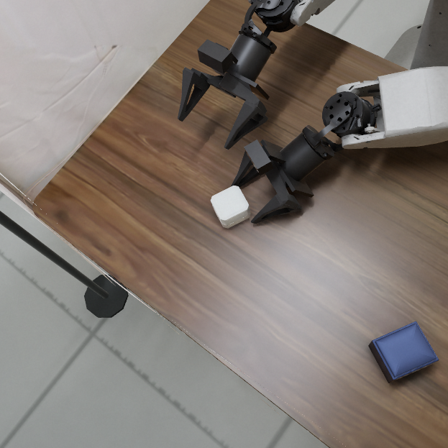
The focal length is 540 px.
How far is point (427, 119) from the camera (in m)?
0.736
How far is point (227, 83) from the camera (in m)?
0.791
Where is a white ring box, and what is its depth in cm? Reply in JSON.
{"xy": [228, 215], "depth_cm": 86.6}
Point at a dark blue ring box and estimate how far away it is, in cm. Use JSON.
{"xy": [406, 346], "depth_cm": 72.8}
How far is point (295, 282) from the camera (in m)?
0.846
